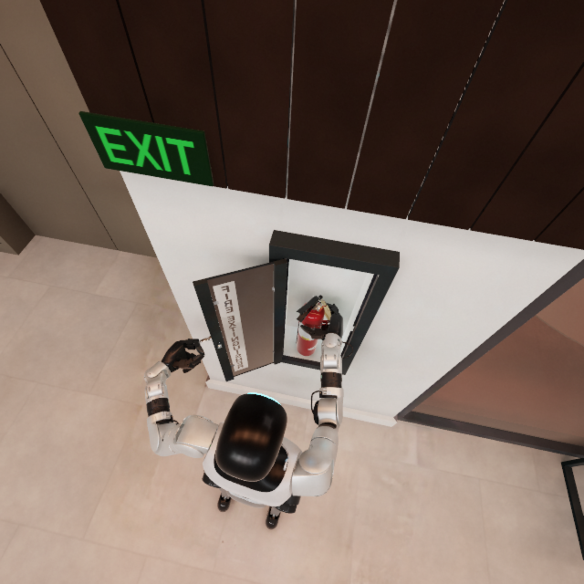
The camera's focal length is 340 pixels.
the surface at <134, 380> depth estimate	1.92 m
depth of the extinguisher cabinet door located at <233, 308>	0.89 m
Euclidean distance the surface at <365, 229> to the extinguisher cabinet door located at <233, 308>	0.39 m
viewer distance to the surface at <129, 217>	2.10 m
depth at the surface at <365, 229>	0.74 m
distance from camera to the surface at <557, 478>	1.75 m
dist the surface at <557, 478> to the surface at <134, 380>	2.31 m
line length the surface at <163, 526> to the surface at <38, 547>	0.53 m
